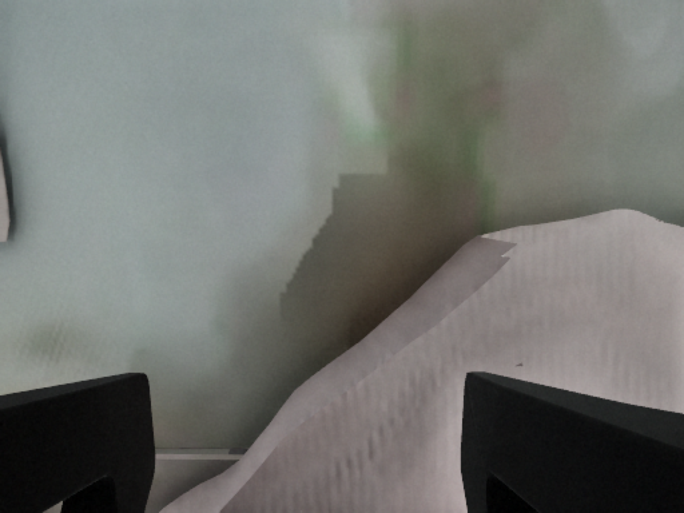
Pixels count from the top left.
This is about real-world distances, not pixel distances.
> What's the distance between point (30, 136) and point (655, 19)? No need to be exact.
roughly 15 centimeters
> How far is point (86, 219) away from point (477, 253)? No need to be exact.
roughly 9 centimeters
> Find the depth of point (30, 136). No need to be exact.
roughly 16 centimeters
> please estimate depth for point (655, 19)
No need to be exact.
roughly 15 centimeters
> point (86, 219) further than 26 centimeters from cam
no
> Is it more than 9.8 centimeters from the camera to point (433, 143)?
yes
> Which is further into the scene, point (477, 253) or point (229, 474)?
point (229, 474)
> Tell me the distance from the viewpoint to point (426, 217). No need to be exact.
roughly 16 centimeters
